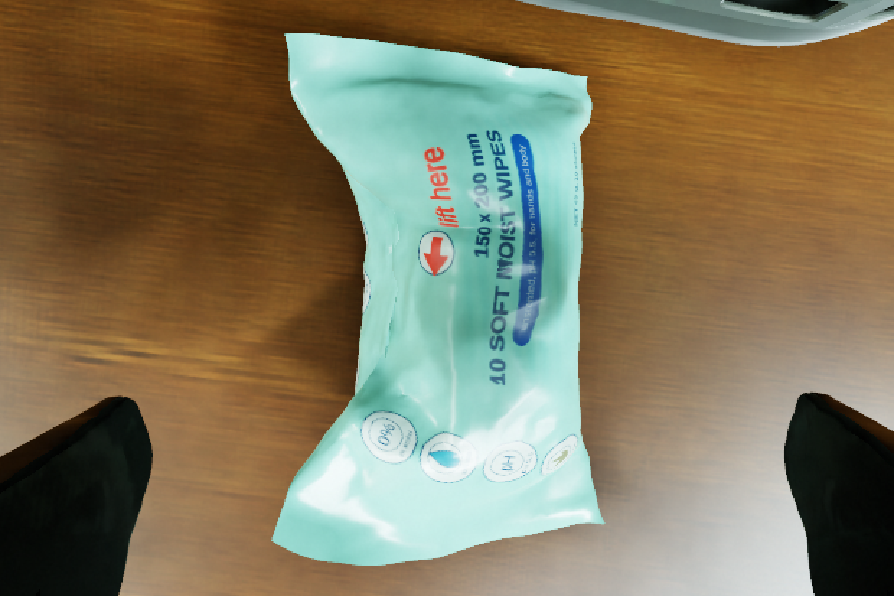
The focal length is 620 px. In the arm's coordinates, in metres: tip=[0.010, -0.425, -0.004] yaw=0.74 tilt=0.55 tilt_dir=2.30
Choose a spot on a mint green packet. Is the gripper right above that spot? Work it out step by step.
Mint green packet: pixel (450, 285)
Going straight down, the gripper lands at: (460, 381)
Error right in the picture ≈ -0.002 m
Error up in the picture ≈ 0.021 m
Picture right, in the arm's axes = (cos(yaw), sin(yaw)) = (cos(0.74), sin(0.74)) = (0.738, 0.674)
Picture up, in the arm's axes = (-sin(yaw), cos(yaw)) = (-0.674, 0.738)
Move = error right * picture right + error up * picture up = -0.002 * (0.738, 0.674) + 0.021 * (-0.674, 0.738) = (-0.016, 0.014) m
Goal = tip + move = (0.010, -0.425) + (-0.016, 0.014) = (-0.006, -0.411) m
Length of the move = sqrt((-0.016)^2 + 0.014^2) = 0.021 m
Lined up (within 0.02 m)? 0.021 >= 0.02, so no
